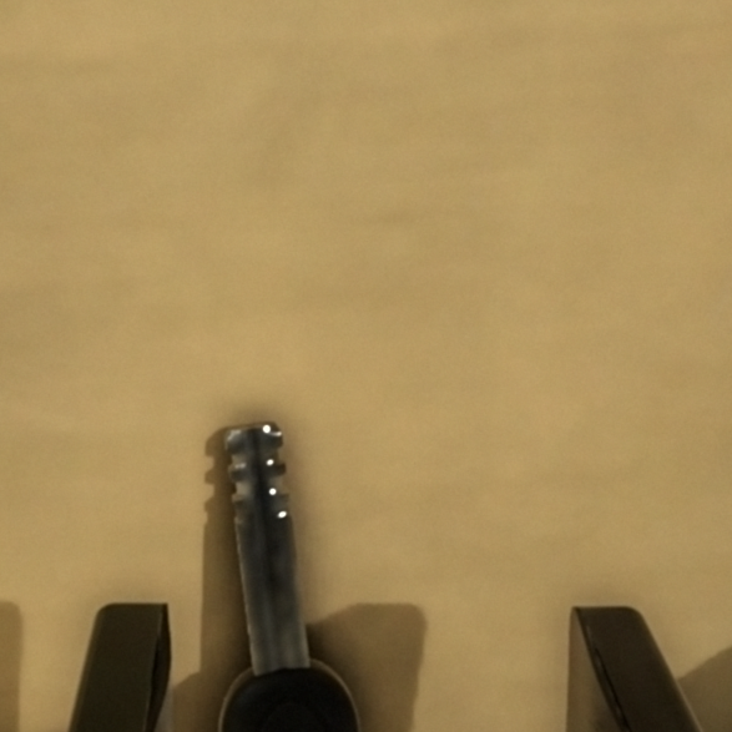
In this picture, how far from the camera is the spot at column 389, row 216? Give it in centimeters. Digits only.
17.6
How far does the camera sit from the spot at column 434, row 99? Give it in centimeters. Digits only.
17.1
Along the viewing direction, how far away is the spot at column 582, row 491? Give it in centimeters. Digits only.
18.9
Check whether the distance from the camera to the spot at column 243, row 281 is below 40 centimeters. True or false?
True.
